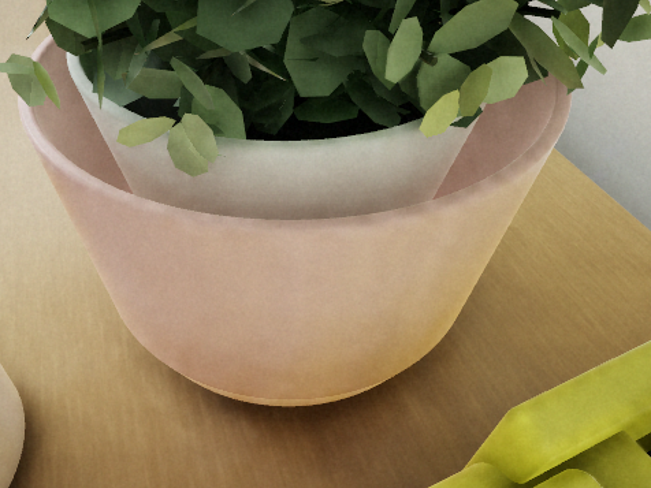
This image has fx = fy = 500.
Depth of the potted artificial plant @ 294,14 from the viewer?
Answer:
approx. 9.5 cm
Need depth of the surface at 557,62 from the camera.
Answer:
approx. 8.5 cm
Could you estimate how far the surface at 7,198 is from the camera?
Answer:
approx. 19.8 cm
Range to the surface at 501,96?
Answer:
approx. 8.5 cm
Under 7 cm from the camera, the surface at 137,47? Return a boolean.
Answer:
false
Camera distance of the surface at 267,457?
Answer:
approx. 13.4 cm
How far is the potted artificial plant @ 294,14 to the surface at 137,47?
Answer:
approx. 2.9 cm
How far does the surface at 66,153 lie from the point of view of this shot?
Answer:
approx. 11.9 cm
